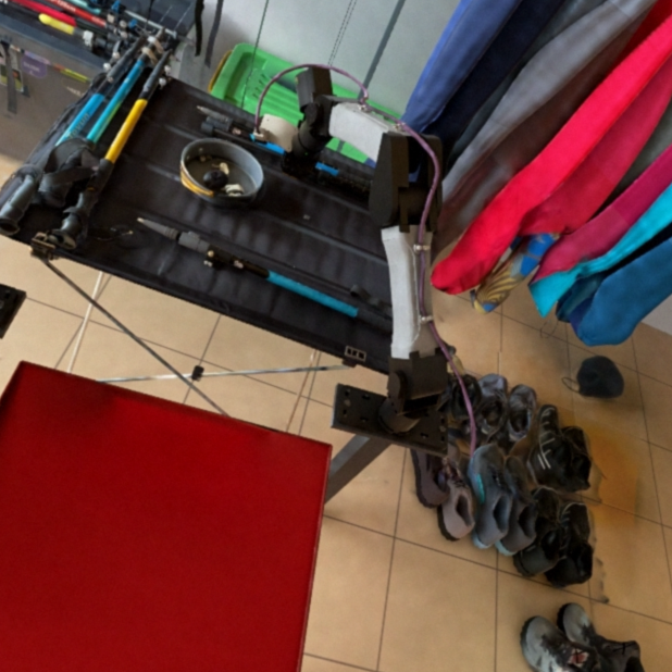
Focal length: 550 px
Input: depth of the red folding furniture at pixel (x=181, y=572)
Output: 77.6 centimetres
Input: depth of the red jacket at pixel (x=632, y=119)
Output: 110.0 centimetres
Input: depth of the point at (x=607, y=60)
Output: 107.1 centimetres
Input: depth of the yellow trekking pole at pixel (x=96, y=183)
Output: 96.9 centimetres
Input: depth of the point at (x=249, y=560)
Output: 80.8 centimetres
Input: depth of the point at (x=169, y=3)
Output: 151.8 centimetres
Input: From the camera's point of view, which is nearer: the point at (x=4, y=125) or the point at (x=249, y=447)?
Output: the point at (x=249, y=447)
Input: How far off is the point at (x=669, y=108) from whoever took this picture?
Output: 109.9 centimetres
